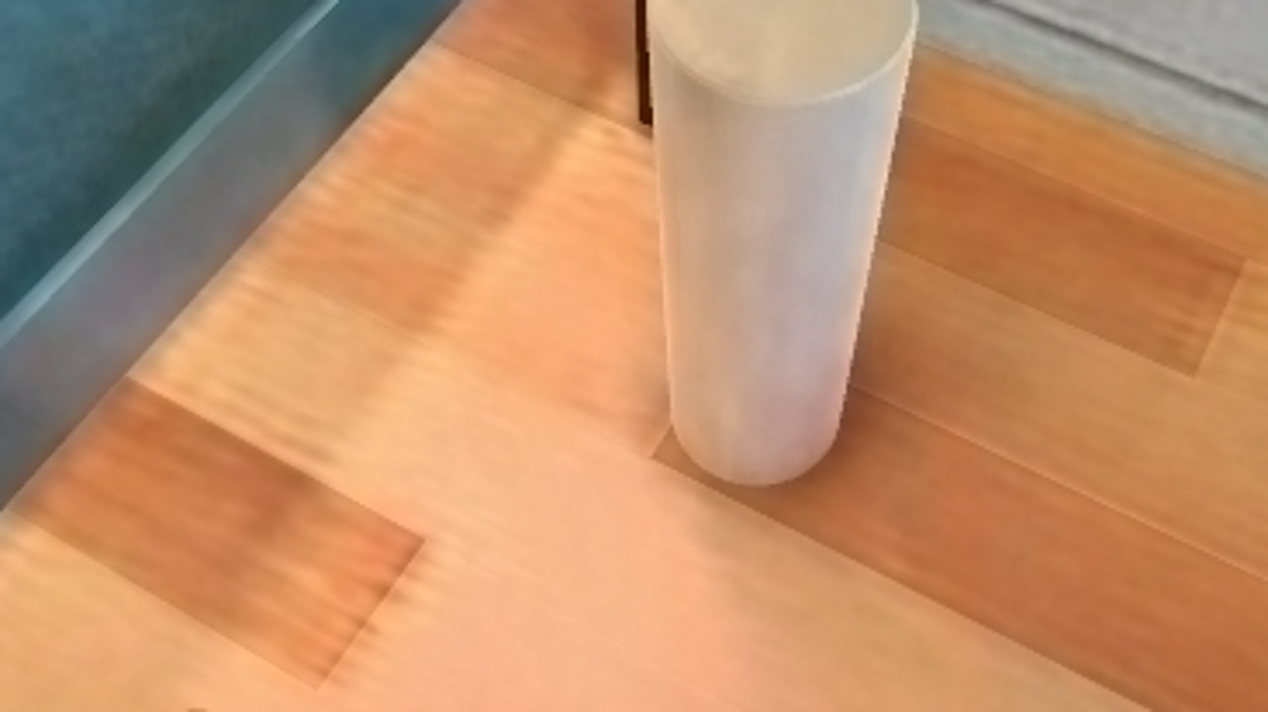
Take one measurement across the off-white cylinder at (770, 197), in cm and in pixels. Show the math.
Actual size ~ 2.8 cm
Edge pixels: (657, 197), (884, 197)
Apparent size = 884 - 657 = 227 px
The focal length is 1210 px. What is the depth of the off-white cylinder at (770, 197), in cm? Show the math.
Depth = focal length * actual size / apparent size = 1210 * 2.8 / 227 = 14.9 cm
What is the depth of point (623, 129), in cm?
23.6
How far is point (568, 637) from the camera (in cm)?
19.1
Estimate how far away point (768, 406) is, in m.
0.177
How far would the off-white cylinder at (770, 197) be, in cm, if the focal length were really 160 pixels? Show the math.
Depth = focal length * actual size / apparent size = 160 * 2.8 / 227 = 2.0 cm
